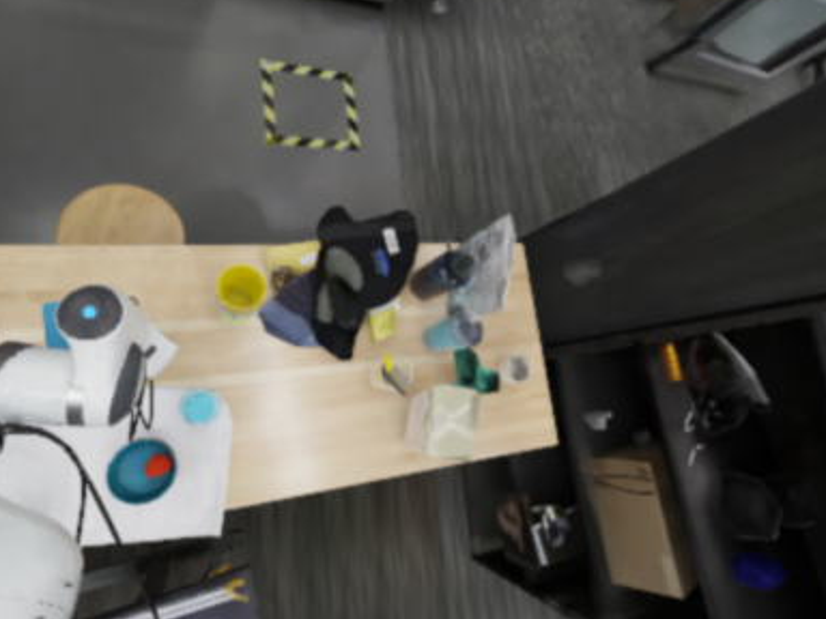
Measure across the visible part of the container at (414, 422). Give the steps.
Real span ≈ 14.0 cm
Edge pixels: (413, 451), (421, 391)
Apparent span = √((421 − 413)² + (451 − 391)²) = 61 px
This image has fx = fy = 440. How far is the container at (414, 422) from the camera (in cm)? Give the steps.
Depth = focal length × real span ÷ apparent span = 440 × 14.0 ÷ 61 = 101.0 cm
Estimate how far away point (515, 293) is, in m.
1.300
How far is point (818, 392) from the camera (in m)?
1.254
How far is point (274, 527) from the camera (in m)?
1.911
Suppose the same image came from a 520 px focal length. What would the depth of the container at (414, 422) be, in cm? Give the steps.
Depth = focal length × real span ÷ apparent span = 520 × 14.0 ÷ 61 = 119.3 cm
